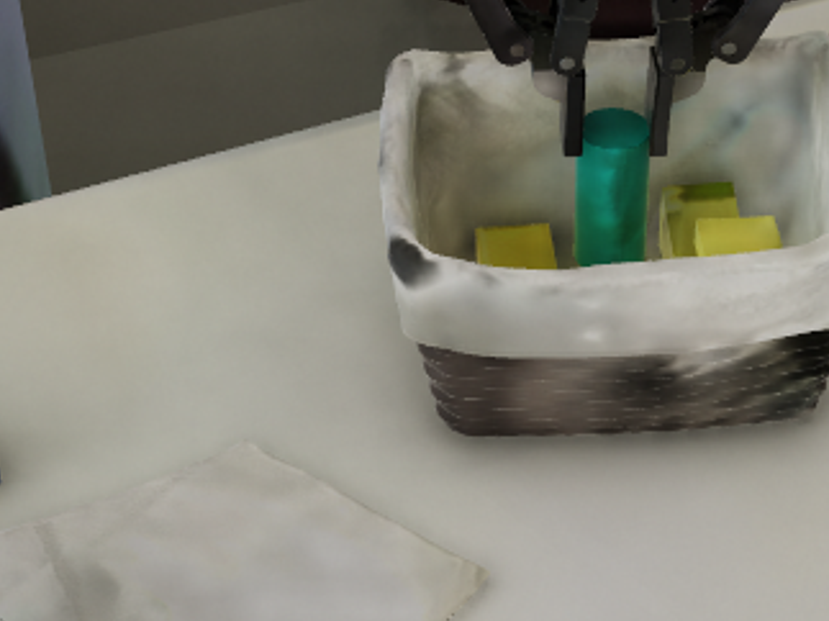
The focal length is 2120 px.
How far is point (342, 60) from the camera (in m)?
2.275
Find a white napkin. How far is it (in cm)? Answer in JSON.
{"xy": [222, 612], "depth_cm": 70.5}
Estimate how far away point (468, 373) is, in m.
0.752
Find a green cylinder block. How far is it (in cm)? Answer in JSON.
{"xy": [609, 180], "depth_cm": 79.6}
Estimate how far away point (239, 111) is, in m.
2.188
